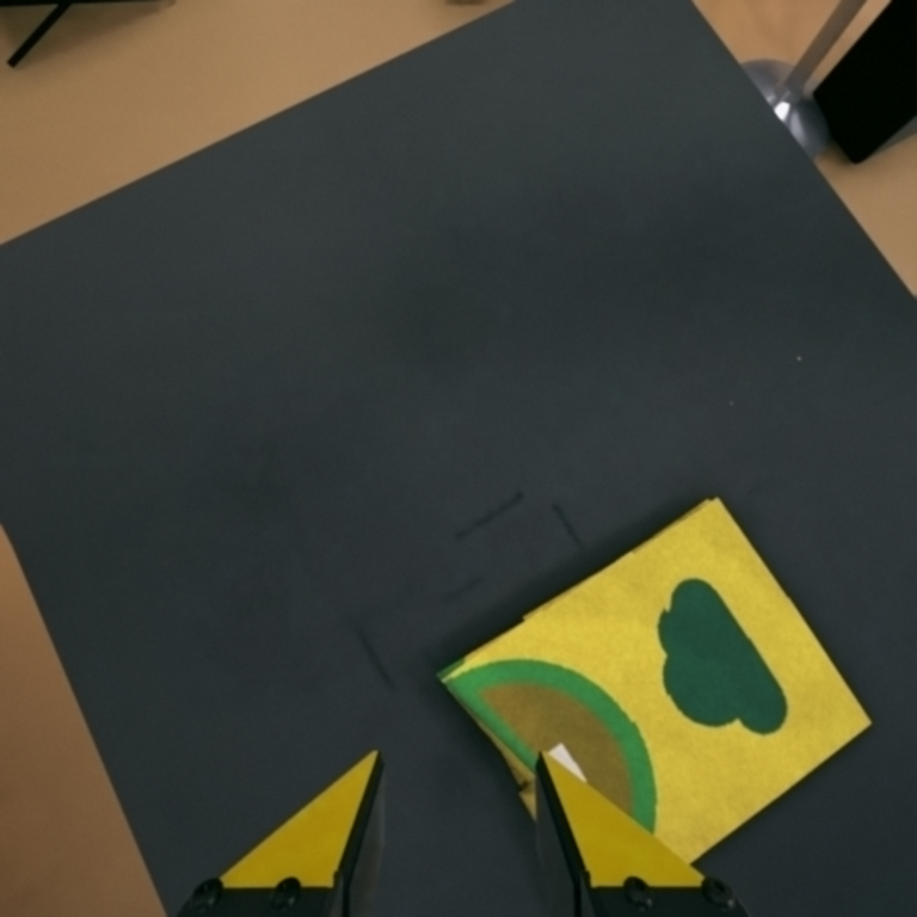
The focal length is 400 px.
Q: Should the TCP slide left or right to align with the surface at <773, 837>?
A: right
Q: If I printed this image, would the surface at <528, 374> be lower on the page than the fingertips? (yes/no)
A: no
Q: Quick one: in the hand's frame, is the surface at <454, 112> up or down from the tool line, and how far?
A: up 389 mm
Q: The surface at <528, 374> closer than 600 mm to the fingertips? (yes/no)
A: yes
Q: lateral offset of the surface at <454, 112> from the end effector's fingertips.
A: left 4 mm
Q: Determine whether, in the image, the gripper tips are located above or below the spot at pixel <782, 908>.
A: above
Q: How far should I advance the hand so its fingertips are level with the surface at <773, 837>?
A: ~178 mm
